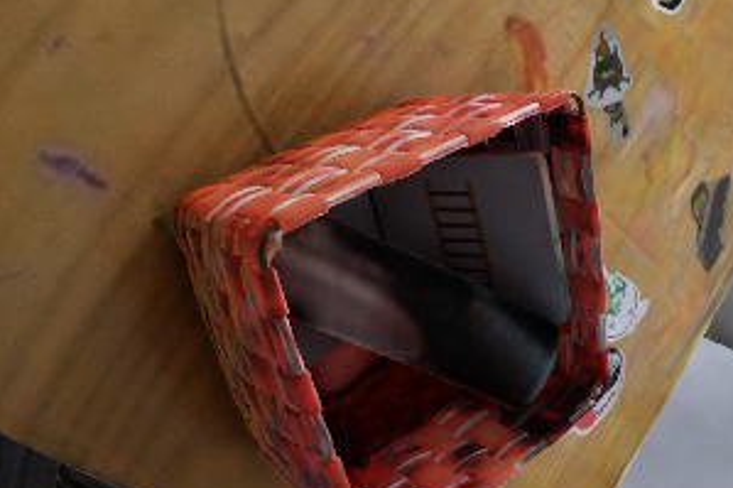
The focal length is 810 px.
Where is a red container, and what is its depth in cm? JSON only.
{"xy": [368, 400], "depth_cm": 33.5}
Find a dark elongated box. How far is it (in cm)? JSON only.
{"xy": [489, 332], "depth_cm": 29.6}
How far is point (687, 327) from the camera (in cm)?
52.8
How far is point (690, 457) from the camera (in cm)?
127.4
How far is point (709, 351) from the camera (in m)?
1.387
